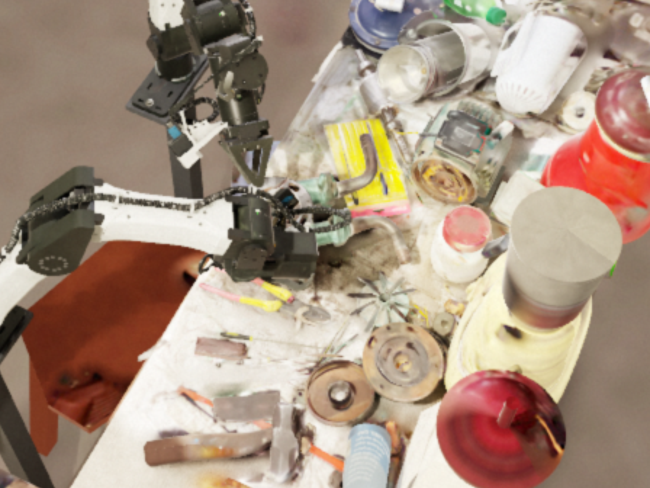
1. How far would I have to move to get from the rusty round flange at 386,353 to the white plastic motor cover at 539,83 in a straight line? Tell me briefly.
~0.57 metres
2. Between the grey-topped tapered container at 581,228 and the rusty round cover at 319,395, which is at greater depth? Answer in a sentence.
That's the rusty round cover.
3. how far is it the point at 372,9 to the point at 314,234
Tell me briefly.
About 0.66 metres, straight-line.
4. Need depth of the point at 620,73 from the camera. Tell me briefly.
About 1.77 metres from the camera.
